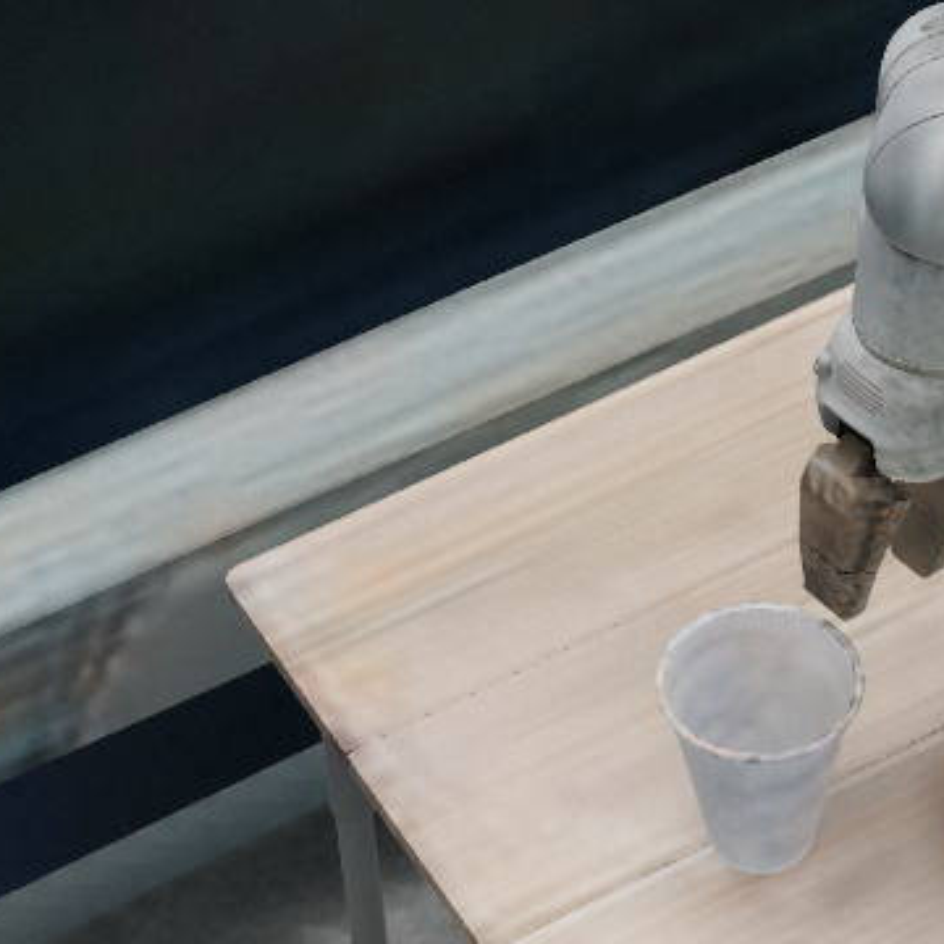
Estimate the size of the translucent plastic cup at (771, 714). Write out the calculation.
Real size ≈ 12.5 cm
Edge pixels: (731, 606), (815, 831)
Apparent size = √((815 - 731)² + (831 - 606)²) = 240 px
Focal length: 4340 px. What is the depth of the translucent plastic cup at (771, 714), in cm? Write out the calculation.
Distance = focal length · real size / apparent size = 4340 · 12.5 / 240 = 226.0 cm
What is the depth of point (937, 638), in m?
2.301
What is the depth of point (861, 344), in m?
2.014
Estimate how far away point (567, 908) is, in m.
2.200
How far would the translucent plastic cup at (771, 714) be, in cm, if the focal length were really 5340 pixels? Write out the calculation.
Distance = focal length · real size / apparent size = 5340 · 12.5 / 240 = 278.1 cm
